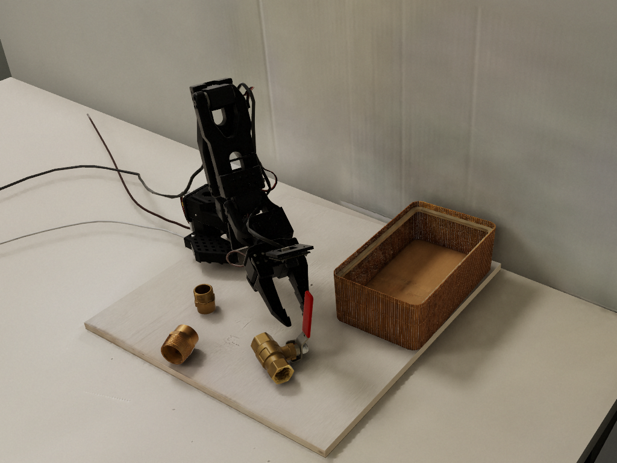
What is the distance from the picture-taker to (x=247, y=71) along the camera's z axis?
1.197 m

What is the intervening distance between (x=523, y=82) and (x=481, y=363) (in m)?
0.325

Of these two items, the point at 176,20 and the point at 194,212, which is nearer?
the point at 194,212

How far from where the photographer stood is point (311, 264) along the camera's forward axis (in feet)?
3.435

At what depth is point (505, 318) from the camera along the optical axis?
93.9 centimetres

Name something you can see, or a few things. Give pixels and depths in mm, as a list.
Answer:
- brass ball valve (277, 354): 861 mm
- small brass fitting (204, 303): 964 mm
- brown box (417, 242): 1060 mm
- brass threaded pipe fitting (178, 345): 881 mm

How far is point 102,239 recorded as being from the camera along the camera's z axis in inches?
45.76

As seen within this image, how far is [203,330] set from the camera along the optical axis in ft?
3.114

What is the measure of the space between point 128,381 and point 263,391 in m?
0.167

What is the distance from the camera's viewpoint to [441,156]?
1.007 meters

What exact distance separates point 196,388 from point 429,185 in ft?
1.370

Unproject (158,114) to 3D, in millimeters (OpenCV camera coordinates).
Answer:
(-280, -219, 1428)

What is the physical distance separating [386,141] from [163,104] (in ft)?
1.695

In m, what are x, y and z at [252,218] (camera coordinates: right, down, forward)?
(-0.067, -0.016, 0.918)

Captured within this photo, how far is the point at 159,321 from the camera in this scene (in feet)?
3.182

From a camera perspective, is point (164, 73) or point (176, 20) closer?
point (176, 20)

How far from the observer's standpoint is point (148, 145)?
1.423m

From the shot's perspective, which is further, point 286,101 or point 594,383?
point 286,101
